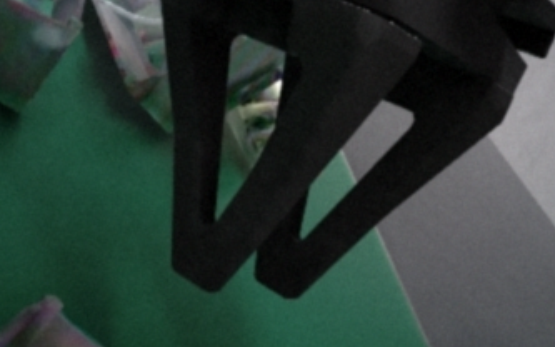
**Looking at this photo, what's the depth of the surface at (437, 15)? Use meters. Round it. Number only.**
0.20

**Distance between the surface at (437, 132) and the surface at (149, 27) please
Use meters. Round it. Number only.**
0.20

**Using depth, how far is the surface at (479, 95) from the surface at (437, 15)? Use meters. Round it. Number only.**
0.04

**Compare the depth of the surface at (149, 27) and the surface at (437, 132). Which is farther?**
surface at (149, 27)

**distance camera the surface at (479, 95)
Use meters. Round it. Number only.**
0.22

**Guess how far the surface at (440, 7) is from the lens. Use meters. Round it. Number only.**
0.20

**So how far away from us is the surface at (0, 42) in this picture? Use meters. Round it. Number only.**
0.31

